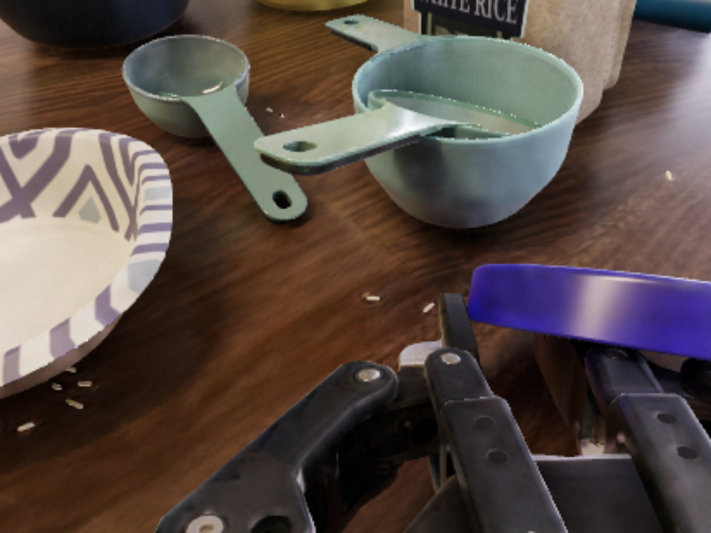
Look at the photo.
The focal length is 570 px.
Compared with the fingertips, the teal utensil located at x=161, y=73 sits off to the side by 163 millimetres left.
Compared with the fingertips, the blue cylinder located at x=704, y=7 sits off to the side by 172 millimetres right.
Compared with the fingertips, the teal container located at x=535, y=85 sits off to the side by 32 millimetres right.
